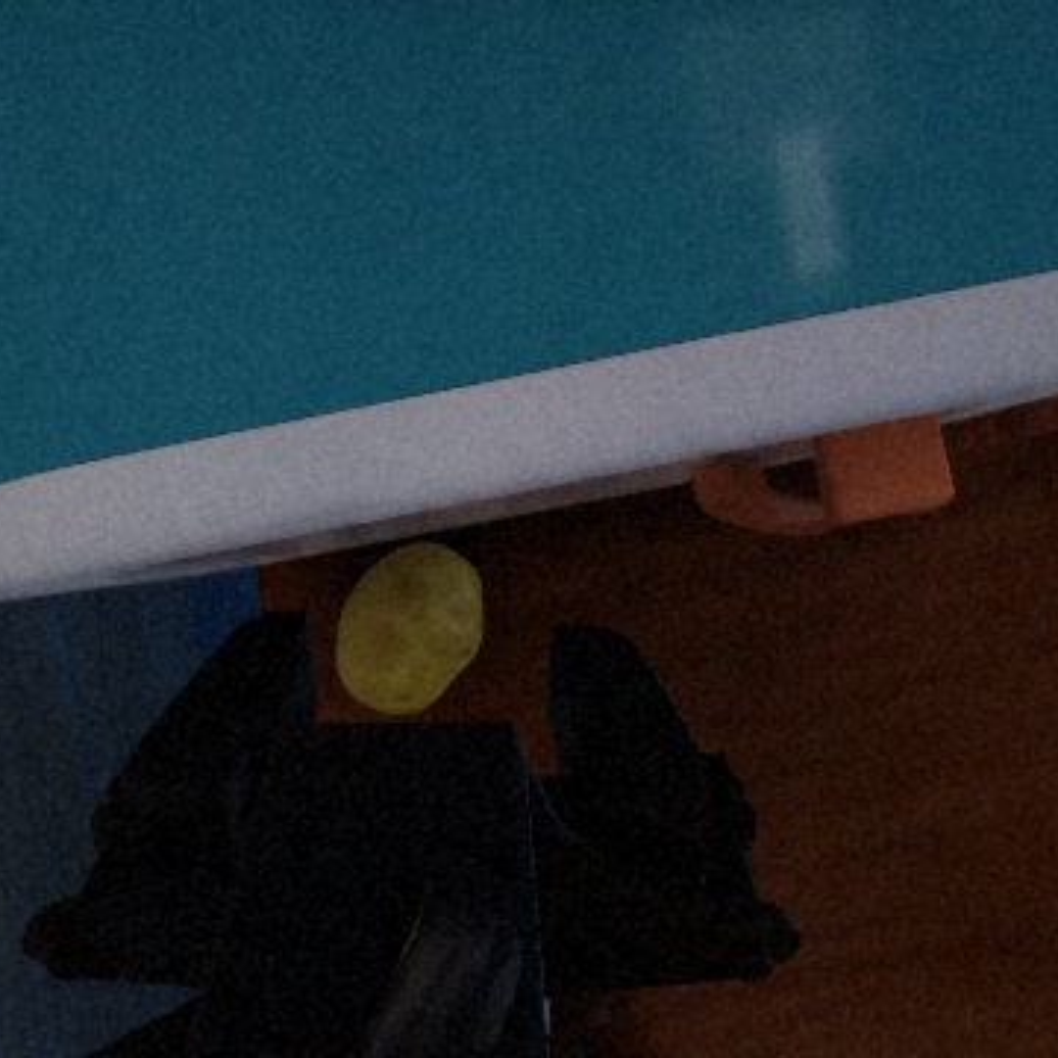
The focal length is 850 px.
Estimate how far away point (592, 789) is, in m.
0.132
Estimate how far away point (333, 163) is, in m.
0.093
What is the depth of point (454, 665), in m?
0.218
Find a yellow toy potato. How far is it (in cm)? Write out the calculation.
Pixel: (389, 659)
Opposite edges: (350, 693), (467, 561)
Size in the image = √((467 − 350)² + (693 − 561)²) = 176 px
Actual size ≈ 4.5 cm
Distance = focal length × actual size / size in the image = 850 × 4.5 / 176 = 21.7 cm
